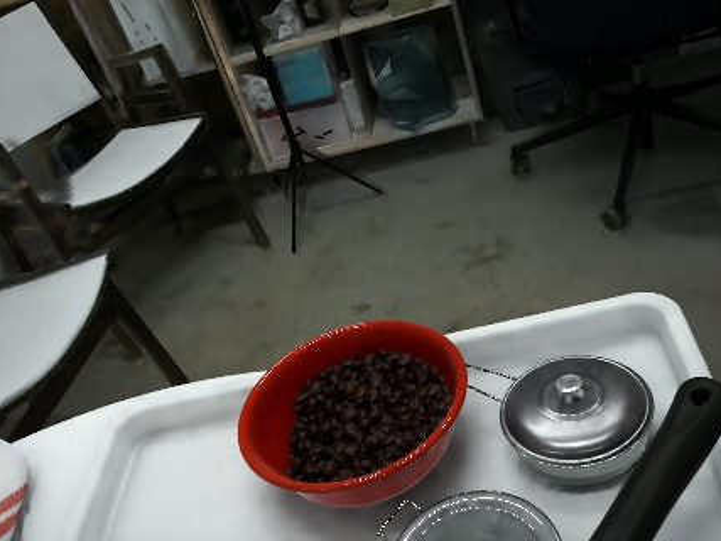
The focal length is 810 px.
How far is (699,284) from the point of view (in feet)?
5.63

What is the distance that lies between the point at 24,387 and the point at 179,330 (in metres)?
0.80

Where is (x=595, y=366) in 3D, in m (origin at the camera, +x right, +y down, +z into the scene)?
(0.156, 0.064, 0.536)

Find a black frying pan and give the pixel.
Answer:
[630, 508]

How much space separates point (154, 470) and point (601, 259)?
1458mm

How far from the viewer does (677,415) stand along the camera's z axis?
0.42m

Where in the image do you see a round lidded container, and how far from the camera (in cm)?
[598, 398], 50.9 cm

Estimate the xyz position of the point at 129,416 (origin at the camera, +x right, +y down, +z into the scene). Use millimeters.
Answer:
(-185, 117, 659)

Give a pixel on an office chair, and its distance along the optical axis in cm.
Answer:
(574, 21), 175.4 cm

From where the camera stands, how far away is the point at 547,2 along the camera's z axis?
71.86 inches

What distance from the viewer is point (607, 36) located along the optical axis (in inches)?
68.20

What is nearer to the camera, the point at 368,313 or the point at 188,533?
the point at 188,533

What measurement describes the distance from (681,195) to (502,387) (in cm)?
159.3

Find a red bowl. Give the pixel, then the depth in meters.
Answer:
(265, 406), 0.591 meters

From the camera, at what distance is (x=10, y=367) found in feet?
4.91

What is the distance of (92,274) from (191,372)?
0.47 m

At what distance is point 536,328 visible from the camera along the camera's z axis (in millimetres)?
600

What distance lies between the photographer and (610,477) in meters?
0.50

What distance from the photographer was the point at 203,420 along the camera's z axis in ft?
2.17

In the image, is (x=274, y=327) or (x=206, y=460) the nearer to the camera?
(x=206, y=460)

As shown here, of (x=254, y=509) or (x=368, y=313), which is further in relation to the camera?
(x=368, y=313)
